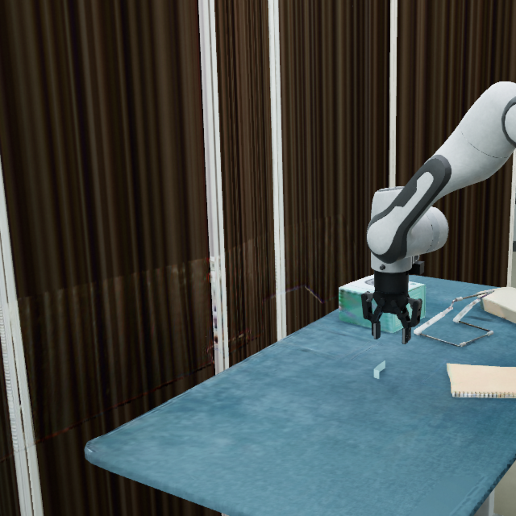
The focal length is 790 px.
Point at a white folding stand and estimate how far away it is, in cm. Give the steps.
Position in the image: (433, 320)
Endpoints: (451, 302), (462, 346)
Apparent size = √((462 − 451)² + (346 − 302)²) = 45 px
True size ≈ 11.4 cm
Distance = focal length × true size ÷ apparent size = 790 × 11.4 ÷ 45 = 200.1 cm
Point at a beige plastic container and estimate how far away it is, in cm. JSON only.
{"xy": [485, 305], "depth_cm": 221.8}
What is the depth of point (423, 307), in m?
2.19
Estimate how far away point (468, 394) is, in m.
1.68
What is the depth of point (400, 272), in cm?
168.1
